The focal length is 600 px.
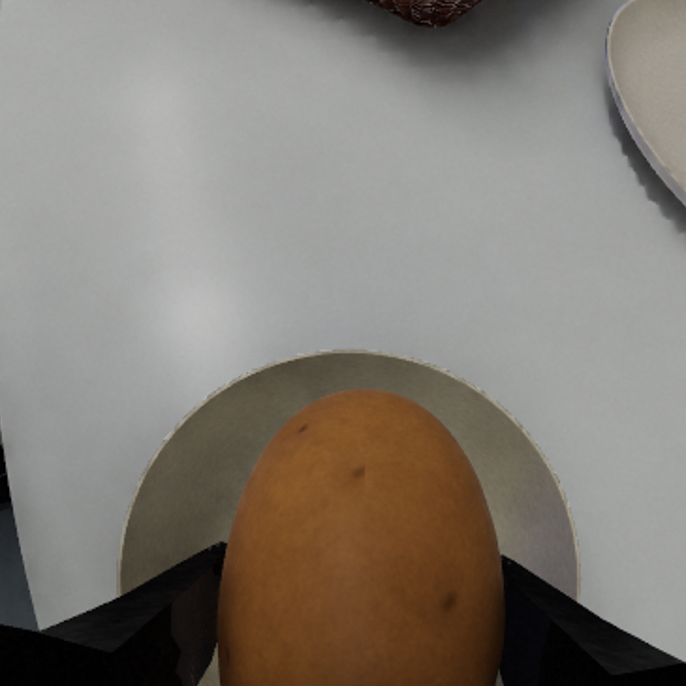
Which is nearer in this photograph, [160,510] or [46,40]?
[160,510]

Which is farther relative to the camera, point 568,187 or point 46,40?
point 46,40

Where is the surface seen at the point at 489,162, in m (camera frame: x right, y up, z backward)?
(0.070, 0.089, -0.278)

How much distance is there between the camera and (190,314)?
9.94 inches

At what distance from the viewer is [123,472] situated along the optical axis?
23.1 cm

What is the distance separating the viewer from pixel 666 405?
241 mm

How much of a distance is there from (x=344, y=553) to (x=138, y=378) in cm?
17.2

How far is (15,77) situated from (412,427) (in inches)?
13.05

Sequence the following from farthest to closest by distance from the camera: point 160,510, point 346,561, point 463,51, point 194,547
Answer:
point 463,51 → point 194,547 → point 160,510 → point 346,561

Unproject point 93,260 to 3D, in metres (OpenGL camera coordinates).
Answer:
(-0.115, 0.041, -0.262)

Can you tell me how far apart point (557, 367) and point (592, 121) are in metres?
0.143

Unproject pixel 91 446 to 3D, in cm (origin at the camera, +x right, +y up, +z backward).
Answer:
(-10.6, -4.1, -23.5)

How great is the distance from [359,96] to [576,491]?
8.43 inches

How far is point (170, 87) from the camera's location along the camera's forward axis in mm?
294

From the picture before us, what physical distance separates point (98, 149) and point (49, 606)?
0.722ft

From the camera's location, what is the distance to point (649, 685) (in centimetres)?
6.3

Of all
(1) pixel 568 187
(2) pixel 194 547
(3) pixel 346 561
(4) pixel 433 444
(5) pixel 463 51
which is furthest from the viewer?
(5) pixel 463 51

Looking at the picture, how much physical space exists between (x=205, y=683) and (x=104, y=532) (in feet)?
0.259

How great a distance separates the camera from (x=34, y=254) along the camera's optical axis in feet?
0.865

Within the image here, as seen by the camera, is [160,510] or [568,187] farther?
[568,187]

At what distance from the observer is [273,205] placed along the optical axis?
0.269 m

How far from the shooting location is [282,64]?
0.975 feet

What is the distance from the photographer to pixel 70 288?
25.7 cm
